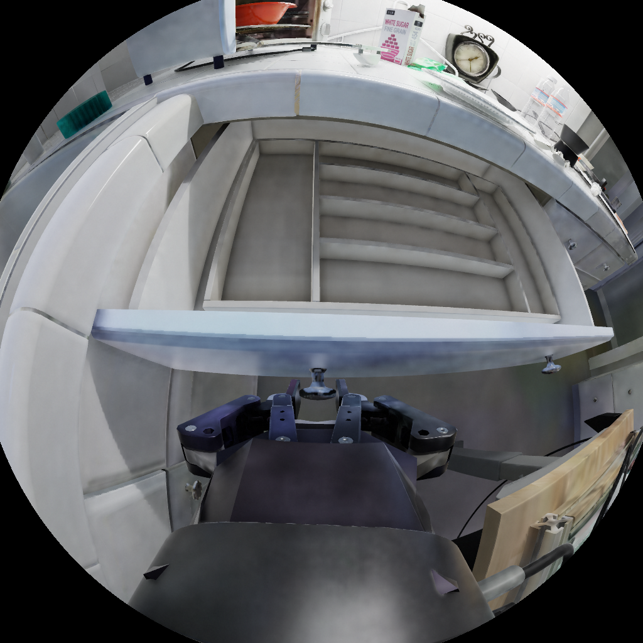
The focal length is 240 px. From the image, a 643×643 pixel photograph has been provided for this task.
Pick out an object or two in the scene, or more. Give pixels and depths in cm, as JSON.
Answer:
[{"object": "white plate", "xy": [453, 90], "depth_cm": 18.2}, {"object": "counter drawer", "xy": [581, 265], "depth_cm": 40.8}]

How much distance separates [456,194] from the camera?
33.6cm

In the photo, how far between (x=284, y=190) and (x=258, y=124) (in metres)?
0.216

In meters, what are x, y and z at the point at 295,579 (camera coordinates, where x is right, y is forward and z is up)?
(-0.003, 0.016, -0.032)

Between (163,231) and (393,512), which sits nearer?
(393,512)

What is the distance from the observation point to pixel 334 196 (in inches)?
10.86

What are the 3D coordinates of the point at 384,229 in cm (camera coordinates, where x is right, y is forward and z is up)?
(8.7, 30.3, 12.8)

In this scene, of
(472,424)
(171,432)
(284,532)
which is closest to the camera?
(284,532)

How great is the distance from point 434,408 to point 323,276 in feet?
3.168

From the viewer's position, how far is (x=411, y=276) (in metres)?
0.279

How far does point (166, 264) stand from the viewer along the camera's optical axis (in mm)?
176

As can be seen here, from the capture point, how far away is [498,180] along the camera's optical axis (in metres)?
0.373

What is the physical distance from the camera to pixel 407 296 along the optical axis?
268 mm

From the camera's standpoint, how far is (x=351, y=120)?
0.771 feet

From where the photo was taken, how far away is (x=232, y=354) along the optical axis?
13.4cm

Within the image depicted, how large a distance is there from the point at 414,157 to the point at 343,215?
22.7 cm

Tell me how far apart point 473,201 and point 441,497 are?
118.2 cm

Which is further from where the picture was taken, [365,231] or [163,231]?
[365,231]
